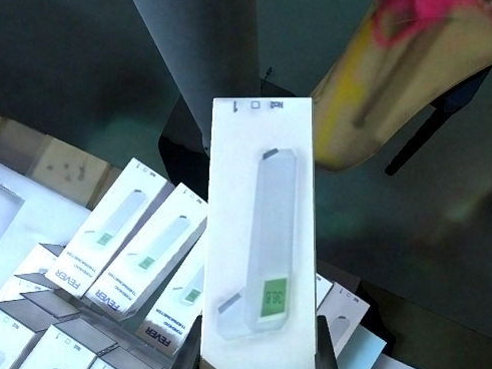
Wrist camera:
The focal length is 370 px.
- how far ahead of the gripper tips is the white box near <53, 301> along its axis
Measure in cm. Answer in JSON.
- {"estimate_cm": 17.7}
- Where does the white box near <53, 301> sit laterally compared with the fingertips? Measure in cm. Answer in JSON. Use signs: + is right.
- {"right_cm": -22.4}
